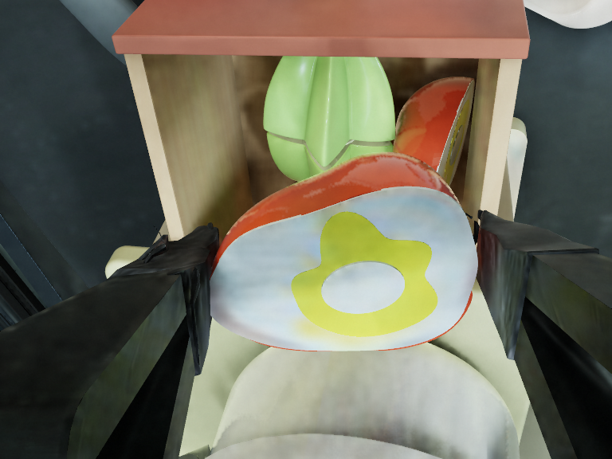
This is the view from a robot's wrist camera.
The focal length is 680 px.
From the camera's viewpoint, the closer of the halved red toy @ (274,281) and pixel (570,315) is pixel (570,315).
When pixel (369,278) and pixel (517,202) are compared by camera distance, the farther is pixel (517,202).
With pixel (320,321) set to zero depth, pixel (241,377) sits at 9 centimeters.
The vector from pixel (369,278) to pixel (517,202) has a length of 21 centimeters.
When pixel (89,229) and pixel (355,329) are compared by camera distance, the farther is pixel (89,229).
In the real scene, pixel (570,315) and the halved red toy @ (274,281) are separated by 5 centimeters, point to point.
A straight line from pixel (355,329) to pixel (89,229) would be 27 centimeters long.
